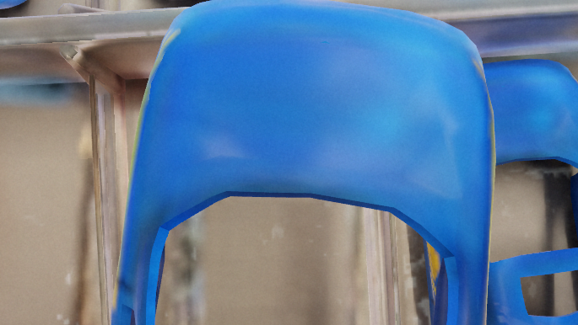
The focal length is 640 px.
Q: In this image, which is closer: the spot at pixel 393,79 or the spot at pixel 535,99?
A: the spot at pixel 393,79
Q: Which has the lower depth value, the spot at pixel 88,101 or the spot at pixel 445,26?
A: the spot at pixel 445,26
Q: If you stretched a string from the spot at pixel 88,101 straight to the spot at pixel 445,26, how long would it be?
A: 13.4 cm
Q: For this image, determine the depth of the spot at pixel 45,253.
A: 19.8 cm
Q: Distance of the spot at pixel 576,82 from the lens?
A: 17.8 cm
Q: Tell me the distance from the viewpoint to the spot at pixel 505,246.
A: 19.6 cm
